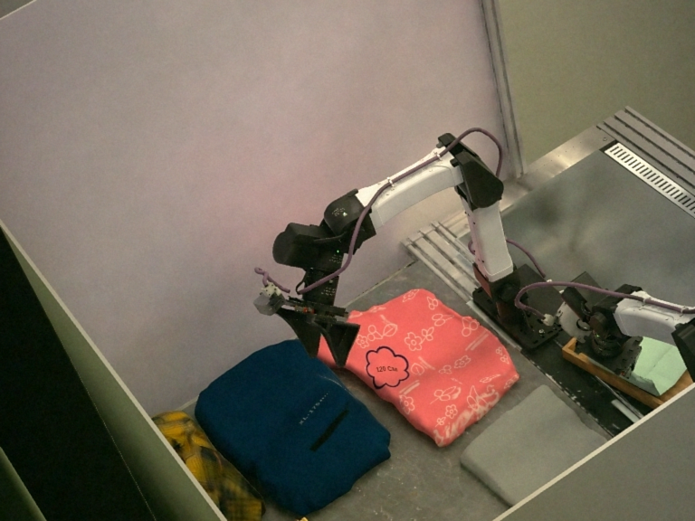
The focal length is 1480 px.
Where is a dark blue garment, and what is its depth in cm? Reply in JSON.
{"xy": [276, 444], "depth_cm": 271.1}
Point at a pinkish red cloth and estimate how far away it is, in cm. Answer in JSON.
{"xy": [445, 366], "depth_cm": 282.0}
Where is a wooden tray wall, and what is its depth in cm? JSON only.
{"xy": [568, 354], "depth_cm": 277.5}
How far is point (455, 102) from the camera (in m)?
2.997
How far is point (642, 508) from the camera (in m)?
1.626
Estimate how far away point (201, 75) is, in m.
2.597
